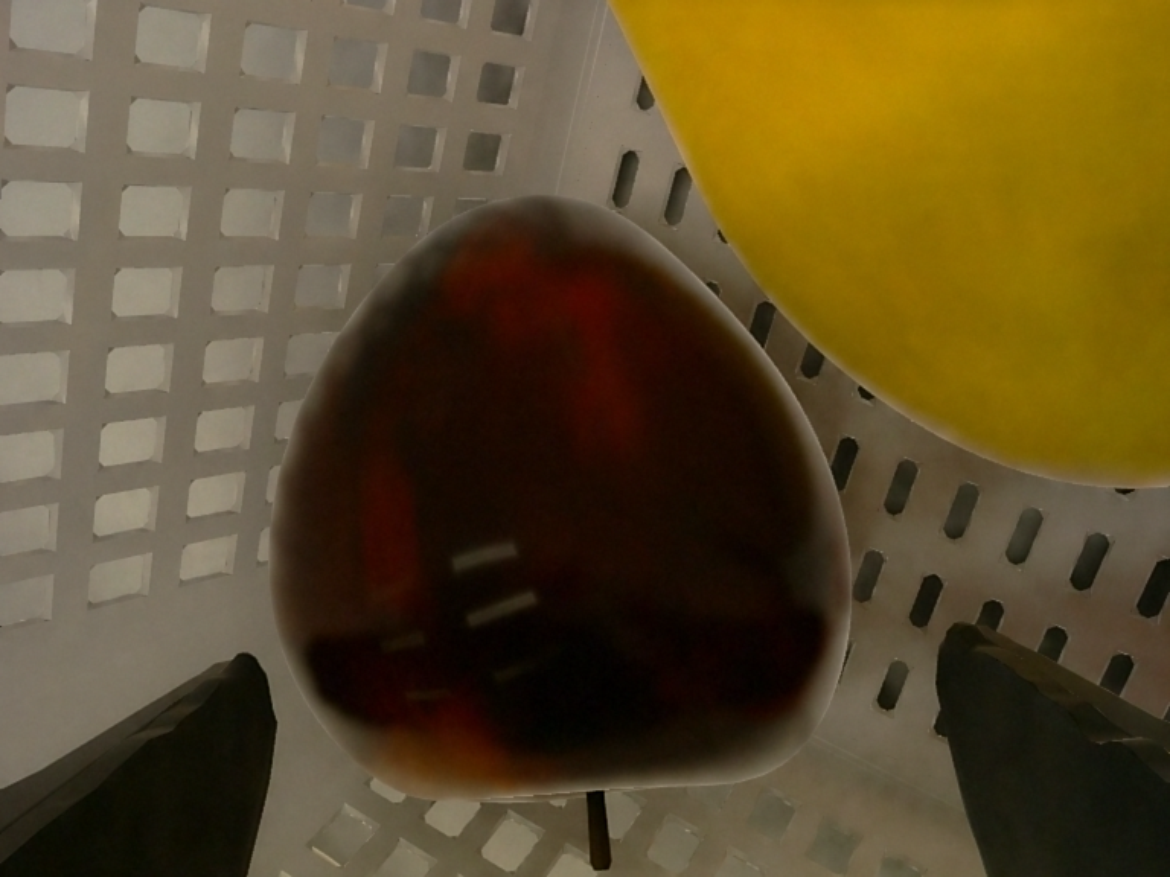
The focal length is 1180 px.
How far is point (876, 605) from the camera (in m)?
0.19
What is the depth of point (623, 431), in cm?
13.3
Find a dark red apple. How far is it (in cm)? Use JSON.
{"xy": [492, 449], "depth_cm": 13.0}
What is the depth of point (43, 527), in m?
0.29
